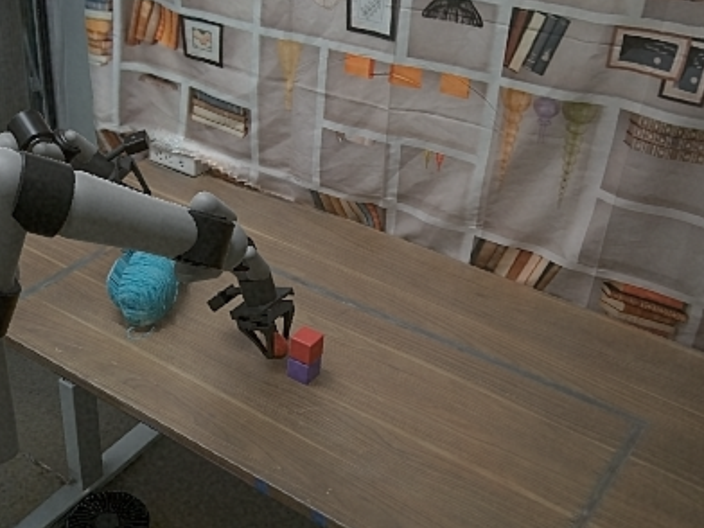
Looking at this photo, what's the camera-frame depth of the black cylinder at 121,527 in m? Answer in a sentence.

The depth is 2.31 m.

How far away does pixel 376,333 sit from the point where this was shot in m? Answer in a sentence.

That's 1.75 m.

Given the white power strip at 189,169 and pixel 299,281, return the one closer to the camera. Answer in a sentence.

Pixel 299,281 is nearer.

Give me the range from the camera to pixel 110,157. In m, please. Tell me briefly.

Around 1.69 m.

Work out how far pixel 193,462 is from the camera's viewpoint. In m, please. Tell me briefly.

Somewhere near 2.64 m.

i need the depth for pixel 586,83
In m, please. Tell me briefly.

Looks like 1.70 m.

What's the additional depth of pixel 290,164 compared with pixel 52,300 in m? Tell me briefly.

0.33 m more distance.

